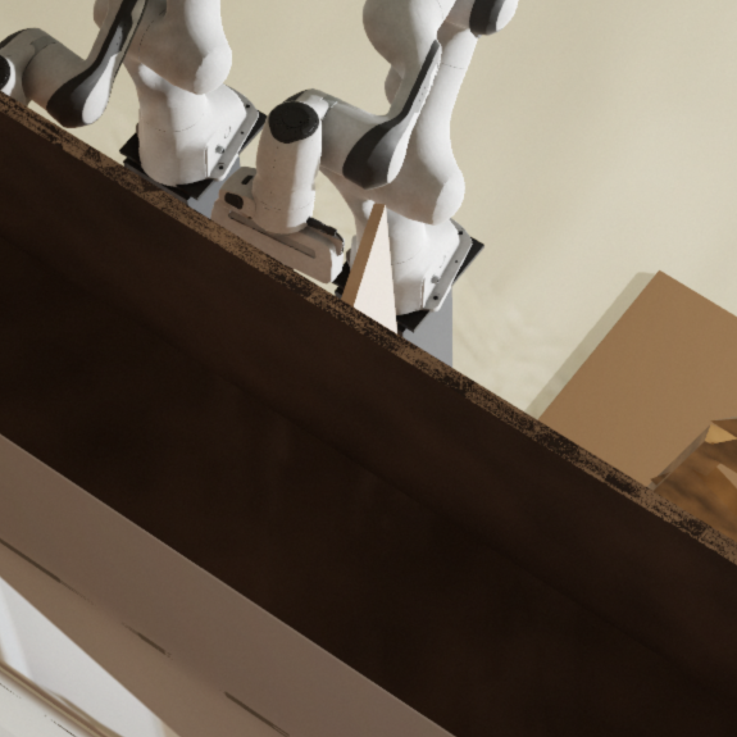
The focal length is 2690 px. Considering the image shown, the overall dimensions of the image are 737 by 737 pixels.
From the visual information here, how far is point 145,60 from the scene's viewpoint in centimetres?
428.4

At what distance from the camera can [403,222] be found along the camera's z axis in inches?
167.04

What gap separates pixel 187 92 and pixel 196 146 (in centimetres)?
13.5

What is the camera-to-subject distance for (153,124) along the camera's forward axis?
4450 millimetres

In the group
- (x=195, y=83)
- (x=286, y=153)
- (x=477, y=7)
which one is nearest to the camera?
(x=286, y=153)

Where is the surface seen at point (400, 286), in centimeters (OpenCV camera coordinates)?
(5.2, -13.3, 436.7)

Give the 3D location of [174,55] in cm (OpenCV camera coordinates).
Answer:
(-30.5, -49.3, 424.0)

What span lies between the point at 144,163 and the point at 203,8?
0.426m

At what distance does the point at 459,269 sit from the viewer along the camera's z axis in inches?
175.61

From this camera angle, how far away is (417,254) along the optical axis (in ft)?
14.182

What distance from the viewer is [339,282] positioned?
14.617 feet

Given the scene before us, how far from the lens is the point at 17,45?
4.021 m

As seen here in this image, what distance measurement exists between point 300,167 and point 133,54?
73.5 centimetres

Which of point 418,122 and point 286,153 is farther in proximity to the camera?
point 418,122

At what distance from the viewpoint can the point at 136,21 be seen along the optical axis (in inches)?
158.51

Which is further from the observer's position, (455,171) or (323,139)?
(455,171)

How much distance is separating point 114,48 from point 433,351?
896 mm

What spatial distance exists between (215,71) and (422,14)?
1.762 feet

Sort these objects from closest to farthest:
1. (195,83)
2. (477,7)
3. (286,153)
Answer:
(286,153), (477,7), (195,83)

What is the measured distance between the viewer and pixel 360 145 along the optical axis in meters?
3.692

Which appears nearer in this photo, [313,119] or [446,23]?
[313,119]

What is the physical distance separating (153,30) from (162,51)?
38 mm

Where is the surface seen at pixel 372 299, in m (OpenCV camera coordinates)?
(0.006, -0.101, 3.919)
